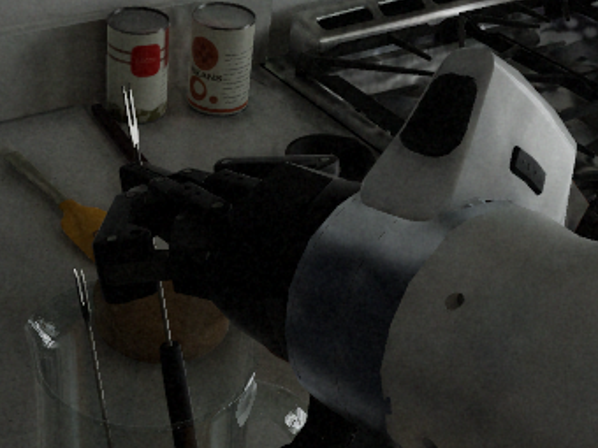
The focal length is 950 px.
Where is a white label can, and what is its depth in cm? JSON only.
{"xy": [226, 74], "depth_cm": 106.9}
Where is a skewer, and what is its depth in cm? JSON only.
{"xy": [175, 359], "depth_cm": 50.1}
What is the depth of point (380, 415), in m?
0.281
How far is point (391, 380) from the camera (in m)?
0.271
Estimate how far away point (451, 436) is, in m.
0.260
